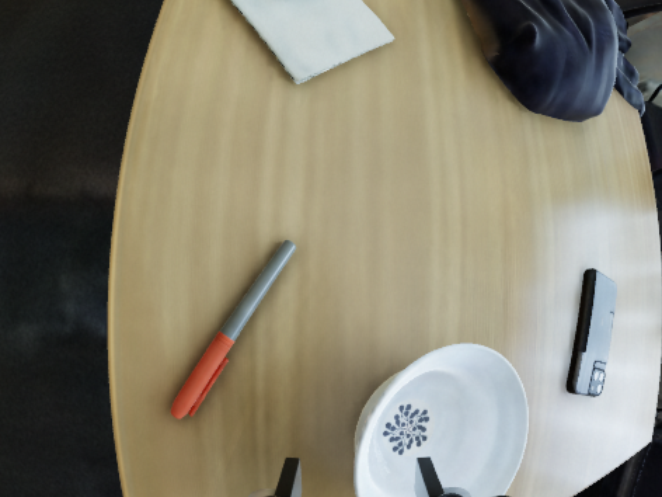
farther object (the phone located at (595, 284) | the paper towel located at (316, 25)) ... The phone.
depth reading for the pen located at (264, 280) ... 0.24 m.
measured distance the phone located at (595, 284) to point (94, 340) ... 1.02 m.
